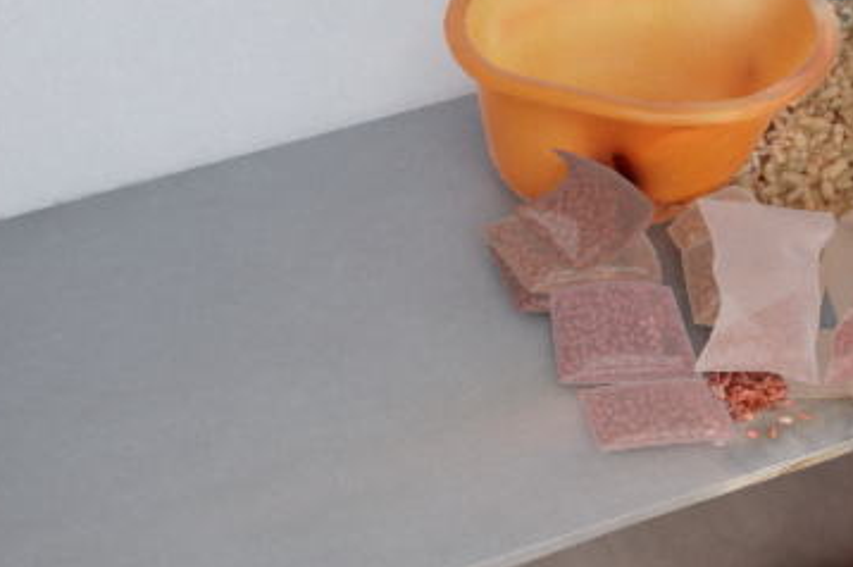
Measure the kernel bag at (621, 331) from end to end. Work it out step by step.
Real size: about 15.0 cm
Endpoints: (552, 337), (683, 327)
Size in pixels = sqrt((683 - 552)^2 + (337 - 327)^2) = 131 px
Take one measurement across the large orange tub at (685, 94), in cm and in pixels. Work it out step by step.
Real size: about 41.6 cm
Endpoints: (443, 35), (783, 107)
Size in pixels = sqrt((783 - 443)^2 + (107 - 35)^2) = 348 px
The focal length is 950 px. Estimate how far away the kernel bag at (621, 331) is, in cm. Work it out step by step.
Depth = focal length * real size / size in pixels = 950 * 15.0 / 131 = 108.8 cm
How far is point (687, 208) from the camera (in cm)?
121.9
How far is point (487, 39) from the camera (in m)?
1.316
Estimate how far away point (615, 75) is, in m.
1.452
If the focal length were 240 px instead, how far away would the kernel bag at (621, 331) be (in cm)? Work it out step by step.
Depth = focal length * real size / size in pixels = 240 * 15.0 / 131 = 27.5 cm
